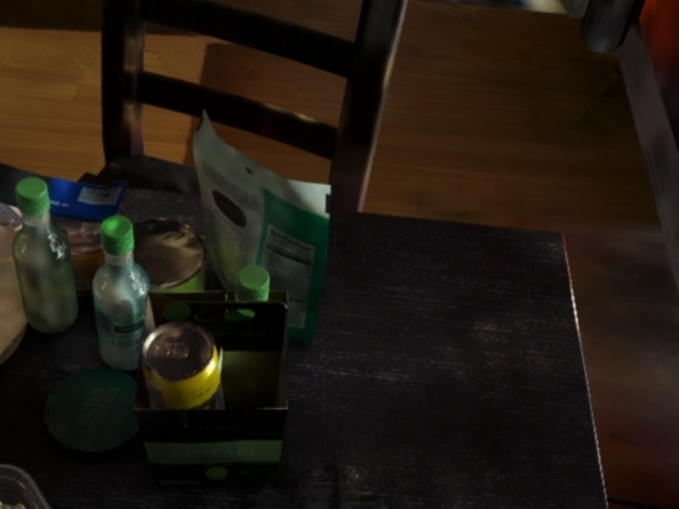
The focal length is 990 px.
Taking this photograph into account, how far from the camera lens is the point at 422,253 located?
3.338 ft

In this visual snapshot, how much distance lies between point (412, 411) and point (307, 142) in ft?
1.961

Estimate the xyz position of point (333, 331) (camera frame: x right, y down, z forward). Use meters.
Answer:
(-0.005, 0.073, 0.935)

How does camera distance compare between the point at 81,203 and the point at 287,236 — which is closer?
the point at 287,236

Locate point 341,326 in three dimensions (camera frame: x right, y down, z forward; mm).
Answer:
(2, 68, 941)

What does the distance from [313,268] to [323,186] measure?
8.4 cm

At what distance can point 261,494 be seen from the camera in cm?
80.9

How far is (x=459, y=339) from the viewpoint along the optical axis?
3.103 feet

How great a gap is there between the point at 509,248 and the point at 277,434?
1.257ft

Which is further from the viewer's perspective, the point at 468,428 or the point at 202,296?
the point at 468,428

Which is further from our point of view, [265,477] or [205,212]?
[205,212]

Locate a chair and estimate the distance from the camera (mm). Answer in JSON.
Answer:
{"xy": [325, 53], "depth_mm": 1306}

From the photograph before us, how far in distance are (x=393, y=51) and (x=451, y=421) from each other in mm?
565

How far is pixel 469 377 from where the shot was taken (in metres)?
0.917

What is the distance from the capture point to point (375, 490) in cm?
82.4

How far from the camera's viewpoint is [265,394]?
821 millimetres

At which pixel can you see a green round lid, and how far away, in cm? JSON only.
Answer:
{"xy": [83, 401], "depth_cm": 84.2}

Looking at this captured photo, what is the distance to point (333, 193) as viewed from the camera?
140.4cm

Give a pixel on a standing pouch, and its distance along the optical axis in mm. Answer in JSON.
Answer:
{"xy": [247, 210], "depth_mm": 831}

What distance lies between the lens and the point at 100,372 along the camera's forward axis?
0.865 m
